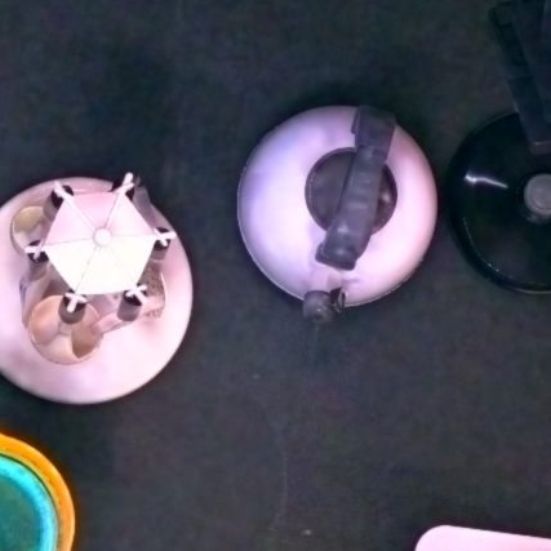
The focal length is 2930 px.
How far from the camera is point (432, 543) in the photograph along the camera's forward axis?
5.856 feet

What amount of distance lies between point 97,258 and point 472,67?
0.359 meters

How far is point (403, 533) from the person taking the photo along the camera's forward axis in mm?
1817

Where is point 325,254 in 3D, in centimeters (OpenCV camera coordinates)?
(3.0, -1.2, 173.3)

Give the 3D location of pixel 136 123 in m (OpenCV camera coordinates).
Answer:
(-0.087, -0.095, 1.834)

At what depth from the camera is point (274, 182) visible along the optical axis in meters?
1.781

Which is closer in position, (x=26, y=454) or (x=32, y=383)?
(x=26, y=454)

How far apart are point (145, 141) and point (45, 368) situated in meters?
0.158

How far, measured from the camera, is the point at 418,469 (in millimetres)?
1825

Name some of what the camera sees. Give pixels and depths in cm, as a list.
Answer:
- round kitchenware (285, 226): 177.6 cm

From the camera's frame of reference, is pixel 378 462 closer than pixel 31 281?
No

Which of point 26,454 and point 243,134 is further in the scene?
point 243,134

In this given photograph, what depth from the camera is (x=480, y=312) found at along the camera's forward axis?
1.845 metres

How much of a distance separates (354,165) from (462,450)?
0.216m

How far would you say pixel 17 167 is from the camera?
182.0 centimetres

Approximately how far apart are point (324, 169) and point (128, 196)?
17.2cm

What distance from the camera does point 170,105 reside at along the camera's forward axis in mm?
1839

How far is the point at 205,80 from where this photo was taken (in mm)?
1844
